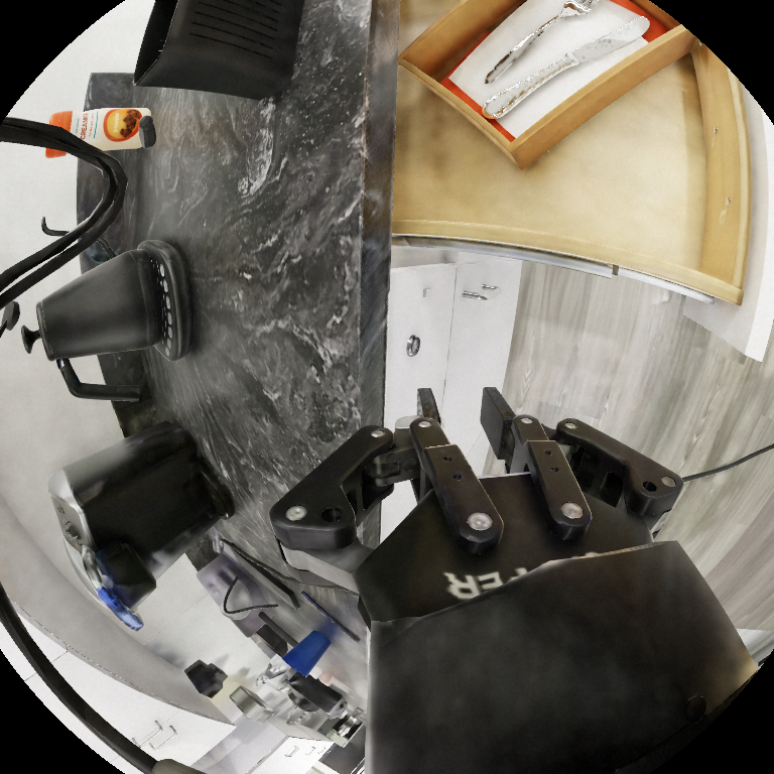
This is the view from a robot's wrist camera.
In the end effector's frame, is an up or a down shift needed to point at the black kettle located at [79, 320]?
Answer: up
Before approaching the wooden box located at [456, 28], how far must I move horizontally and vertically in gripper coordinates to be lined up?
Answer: right 26 millimeters; up 325 millimeters
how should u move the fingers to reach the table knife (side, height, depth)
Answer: right 78 millimeters; up 247 millimeters; forward 125 millimeters
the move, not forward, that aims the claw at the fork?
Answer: right 68 millimeters; up 279 millimeters
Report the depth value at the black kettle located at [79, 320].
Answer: 247 millimeters
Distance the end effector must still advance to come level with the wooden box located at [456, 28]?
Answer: 127 millimeters
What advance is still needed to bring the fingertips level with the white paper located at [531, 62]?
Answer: 121 millimeters
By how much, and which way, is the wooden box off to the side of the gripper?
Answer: right 26 millimeters
